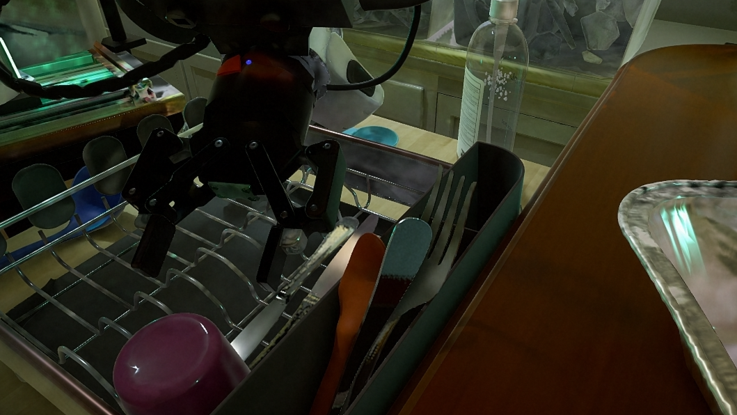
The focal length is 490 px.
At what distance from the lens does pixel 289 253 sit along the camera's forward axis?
316mm

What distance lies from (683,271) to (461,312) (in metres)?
0.116

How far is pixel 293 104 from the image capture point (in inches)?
13.59

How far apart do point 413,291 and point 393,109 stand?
106.0cm

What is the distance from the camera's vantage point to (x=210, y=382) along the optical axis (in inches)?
10.45

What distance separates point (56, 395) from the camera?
304mm

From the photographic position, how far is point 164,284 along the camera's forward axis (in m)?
0.434

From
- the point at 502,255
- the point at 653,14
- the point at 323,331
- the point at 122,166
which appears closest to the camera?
the point at 323,331

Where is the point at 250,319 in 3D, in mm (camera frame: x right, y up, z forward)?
(-107, -101, 446)

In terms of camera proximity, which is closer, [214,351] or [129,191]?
[214,351]

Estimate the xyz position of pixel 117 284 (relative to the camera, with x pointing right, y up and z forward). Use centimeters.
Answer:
(-24.7, -7.6, 49.4)

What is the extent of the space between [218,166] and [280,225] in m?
0.066

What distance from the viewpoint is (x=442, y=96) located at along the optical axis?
1182 mm

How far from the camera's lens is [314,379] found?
280mm

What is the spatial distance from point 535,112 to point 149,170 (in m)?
0.913

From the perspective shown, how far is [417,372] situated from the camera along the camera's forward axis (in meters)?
0.248

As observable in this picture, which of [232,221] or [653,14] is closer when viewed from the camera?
[232,221]
